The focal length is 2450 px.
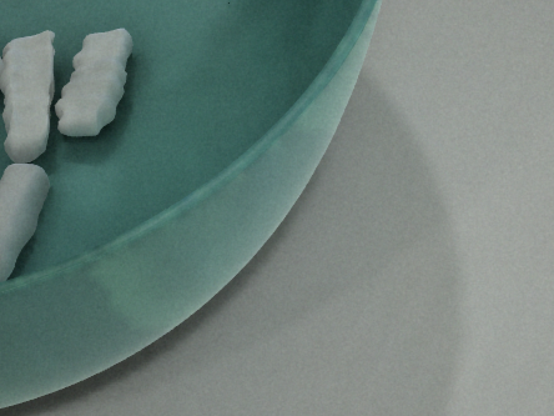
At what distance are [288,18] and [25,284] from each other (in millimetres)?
114

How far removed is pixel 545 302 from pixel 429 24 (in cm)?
6.7

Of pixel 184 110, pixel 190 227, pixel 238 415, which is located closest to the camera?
pixel 190 227

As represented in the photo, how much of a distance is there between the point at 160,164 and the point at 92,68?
2.3 centimetres

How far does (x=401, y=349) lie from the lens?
1.381 feet

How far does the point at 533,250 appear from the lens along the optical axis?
1.416 ft

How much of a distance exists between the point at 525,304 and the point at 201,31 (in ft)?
0.268

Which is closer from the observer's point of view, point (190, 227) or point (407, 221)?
point (190, 227)

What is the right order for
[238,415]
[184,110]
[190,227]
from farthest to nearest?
[184,110], [238,415], [190,227]

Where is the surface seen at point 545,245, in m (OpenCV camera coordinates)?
(0.047, 0.007, 0.432)

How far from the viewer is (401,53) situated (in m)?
0.460

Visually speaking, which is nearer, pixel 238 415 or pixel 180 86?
pixel 238 415

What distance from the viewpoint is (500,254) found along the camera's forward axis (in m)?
0.432

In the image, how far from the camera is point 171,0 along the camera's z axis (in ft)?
1.513

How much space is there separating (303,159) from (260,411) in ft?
0.179

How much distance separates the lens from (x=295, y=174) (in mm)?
382

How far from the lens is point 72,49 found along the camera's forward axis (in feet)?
1.512

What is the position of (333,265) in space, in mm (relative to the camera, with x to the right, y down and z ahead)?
(10, 10, 432)

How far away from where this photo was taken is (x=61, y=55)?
0.460 metres

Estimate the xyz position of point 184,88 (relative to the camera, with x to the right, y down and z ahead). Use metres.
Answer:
(-0.017, -0.022, 0.450)

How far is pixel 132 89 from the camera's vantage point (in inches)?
17.85

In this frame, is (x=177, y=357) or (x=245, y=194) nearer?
(x=245, y=194)
